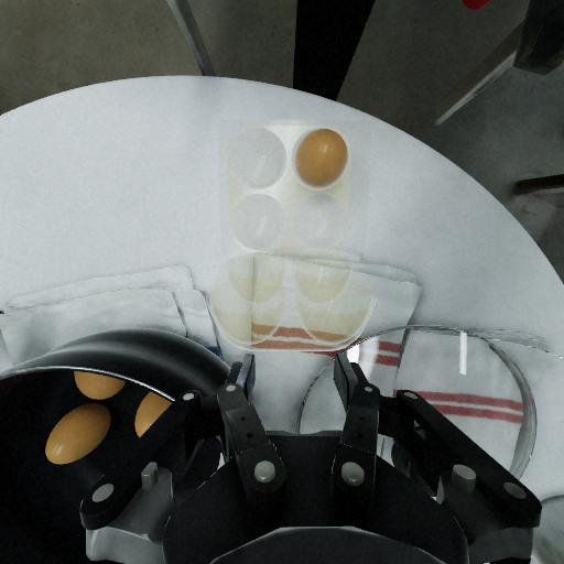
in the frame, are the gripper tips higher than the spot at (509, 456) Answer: Yes.
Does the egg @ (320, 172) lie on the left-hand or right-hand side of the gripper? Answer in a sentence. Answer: To reach the egg @ (320, 172), the hand has to go right.
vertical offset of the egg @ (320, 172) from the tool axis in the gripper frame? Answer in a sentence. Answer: For the arm to point straight at the egg @ (320, 172), its up/down shift in the end effector's frame is 5.1 inches up.
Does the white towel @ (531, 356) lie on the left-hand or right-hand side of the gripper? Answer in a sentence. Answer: To reach the white towel @ (531, 356), the hand has to go right.
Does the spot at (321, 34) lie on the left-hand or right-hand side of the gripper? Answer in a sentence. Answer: To reach the spot at (321, 34), the hand has to go right.
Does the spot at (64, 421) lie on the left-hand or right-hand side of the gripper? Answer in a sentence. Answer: To reach the spot at (64, 421), the hand has to go left.
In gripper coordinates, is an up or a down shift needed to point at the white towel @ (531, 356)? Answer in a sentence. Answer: In the gripper's frame, the vertical direction toward the white towel @ (531, 356) is down.
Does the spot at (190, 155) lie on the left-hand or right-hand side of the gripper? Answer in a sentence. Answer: To reach the spot at (190, 155), the hand has to go left.
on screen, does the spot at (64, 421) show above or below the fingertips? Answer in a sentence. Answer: The spot at (64, 421) appears below the fingertips in the picture.
